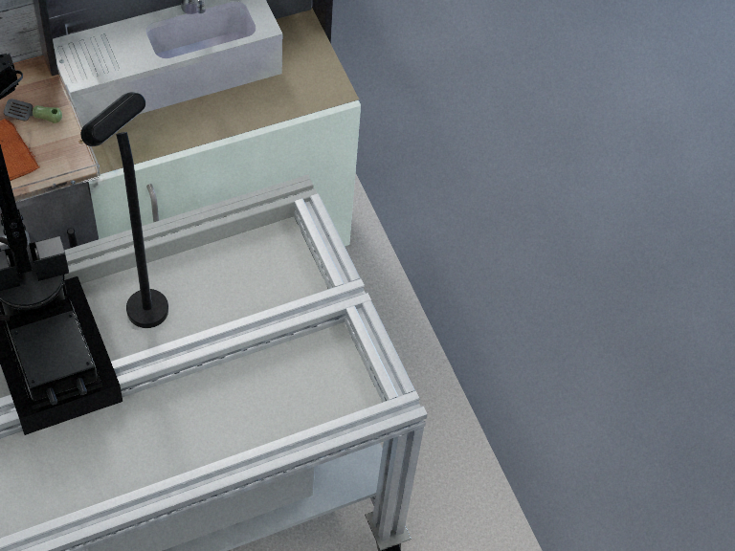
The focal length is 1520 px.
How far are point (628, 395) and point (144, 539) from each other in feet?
3.054

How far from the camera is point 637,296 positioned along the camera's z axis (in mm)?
2788

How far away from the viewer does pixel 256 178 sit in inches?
97.81

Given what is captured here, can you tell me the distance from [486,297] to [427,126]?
0.400 meters

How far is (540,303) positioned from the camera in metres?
2.767

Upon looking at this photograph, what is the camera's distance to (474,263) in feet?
9.206

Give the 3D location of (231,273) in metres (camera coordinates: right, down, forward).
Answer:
(-0.200, -0.004, 2.220)

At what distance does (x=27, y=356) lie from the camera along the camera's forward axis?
1.996m

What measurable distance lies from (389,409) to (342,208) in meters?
0.669

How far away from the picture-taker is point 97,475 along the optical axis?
203.8cm

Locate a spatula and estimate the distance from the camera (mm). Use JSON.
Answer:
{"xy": [42, 111], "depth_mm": 2272}

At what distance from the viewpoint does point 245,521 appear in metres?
2.306

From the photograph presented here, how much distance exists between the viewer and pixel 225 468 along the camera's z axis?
2012 millimetres

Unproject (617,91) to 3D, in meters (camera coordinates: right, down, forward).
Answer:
(0.502, -0.370, 3.043)

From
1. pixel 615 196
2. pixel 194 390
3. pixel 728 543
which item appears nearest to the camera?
pixel 194 390

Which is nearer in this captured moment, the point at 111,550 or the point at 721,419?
the point at 111,550

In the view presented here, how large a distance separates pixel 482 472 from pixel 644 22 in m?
1.095

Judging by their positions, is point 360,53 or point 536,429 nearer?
point 536,429
